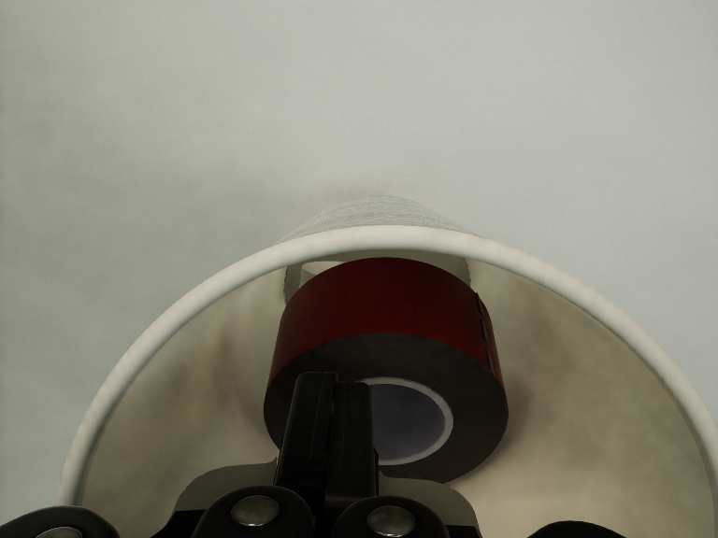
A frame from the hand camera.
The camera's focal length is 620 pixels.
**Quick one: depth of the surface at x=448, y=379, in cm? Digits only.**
12.6

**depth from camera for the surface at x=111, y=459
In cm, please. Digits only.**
8.6

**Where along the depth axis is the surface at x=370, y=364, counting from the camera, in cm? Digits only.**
12.4

